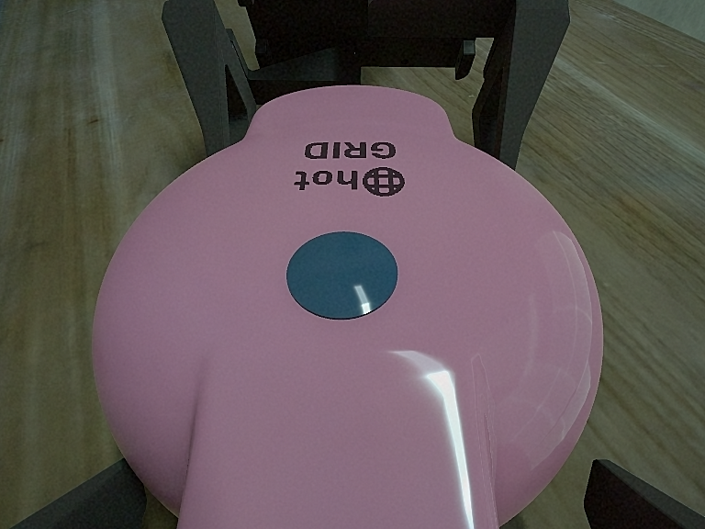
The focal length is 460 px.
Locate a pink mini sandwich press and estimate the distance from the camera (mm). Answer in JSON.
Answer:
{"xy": [359, 215], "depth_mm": 100}

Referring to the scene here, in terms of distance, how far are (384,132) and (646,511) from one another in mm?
100

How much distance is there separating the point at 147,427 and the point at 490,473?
0.058m

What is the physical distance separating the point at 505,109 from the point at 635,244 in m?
0.086

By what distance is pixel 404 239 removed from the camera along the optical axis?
95 mm

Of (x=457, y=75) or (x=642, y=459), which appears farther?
(x=457, y=75)

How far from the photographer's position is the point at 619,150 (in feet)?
0.784

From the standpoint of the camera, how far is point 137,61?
31.7 cm

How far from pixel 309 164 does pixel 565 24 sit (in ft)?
0.371

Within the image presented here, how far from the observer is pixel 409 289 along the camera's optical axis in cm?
8.7

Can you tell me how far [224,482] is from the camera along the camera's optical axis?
0.227 feet

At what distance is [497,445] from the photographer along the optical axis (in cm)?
7.6

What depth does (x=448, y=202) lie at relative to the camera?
0.338 feet

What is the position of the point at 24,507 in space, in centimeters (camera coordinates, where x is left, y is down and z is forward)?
(9.3, 6.9, 13.1)

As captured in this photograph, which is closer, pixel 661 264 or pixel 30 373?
pixel 30 373

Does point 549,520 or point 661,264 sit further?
point 661,264

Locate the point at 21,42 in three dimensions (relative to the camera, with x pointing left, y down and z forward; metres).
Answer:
(0.246, -0.165, 0.342)

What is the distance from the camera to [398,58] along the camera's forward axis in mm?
225
